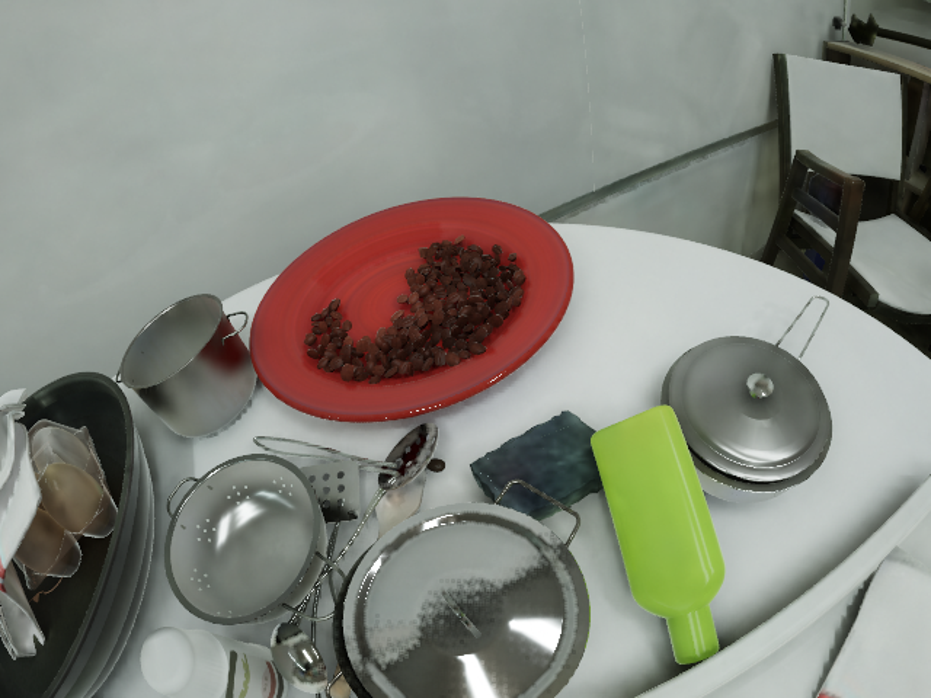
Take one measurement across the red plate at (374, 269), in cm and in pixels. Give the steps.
Real size ≈ 24.8 cm
Edge pixels: (251, 363), (571, 256)
Apparent size = √((571 − 251)² + (363 − 256)²) = 337 px
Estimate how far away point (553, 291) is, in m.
0.309
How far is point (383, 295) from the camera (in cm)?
37.1
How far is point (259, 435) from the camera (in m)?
0.294
